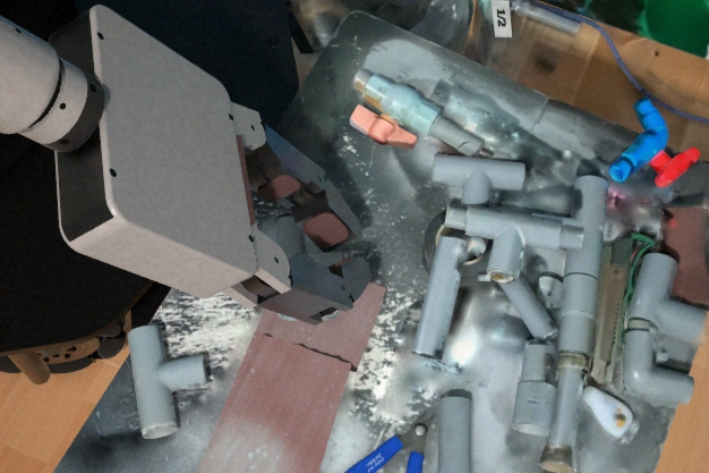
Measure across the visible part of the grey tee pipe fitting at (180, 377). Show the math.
True size ~ 5.6 cm
Opposite edges: (135, 384), (207, 373)
Size in the image = sqrt((207 - 135)**2 + (384 - 373)**2) = 73 px
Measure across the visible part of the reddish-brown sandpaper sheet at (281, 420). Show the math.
True size ~ 8.8 cm
Opposite edges: (226, 400), (329, 438)
Size in the image = sqrt((329 - 226)**2 + (438 - 400)**2) = 110 px
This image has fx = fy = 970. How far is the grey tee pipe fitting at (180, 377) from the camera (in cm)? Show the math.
Depth = focal length * true size / size in the image = 970 * 5.6 / 73 = 74.4 cm
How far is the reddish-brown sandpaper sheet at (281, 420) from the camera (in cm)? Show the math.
Depth = focal length * true size / size in the image = 970 * 8.8 / 110 = 77.6 cm
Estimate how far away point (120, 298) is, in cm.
84.5
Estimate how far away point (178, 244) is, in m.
0.548
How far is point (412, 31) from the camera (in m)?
1.142
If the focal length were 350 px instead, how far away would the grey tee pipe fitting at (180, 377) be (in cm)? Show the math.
Depth = focal length * true size / size in the image = 350 * 5.6 / 73 = 26.8 cm
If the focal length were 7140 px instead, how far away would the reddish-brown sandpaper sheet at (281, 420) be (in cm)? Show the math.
Depth = focal length * true size / size in the image = 7140 * 8.8 / 110 = 571.2 cm
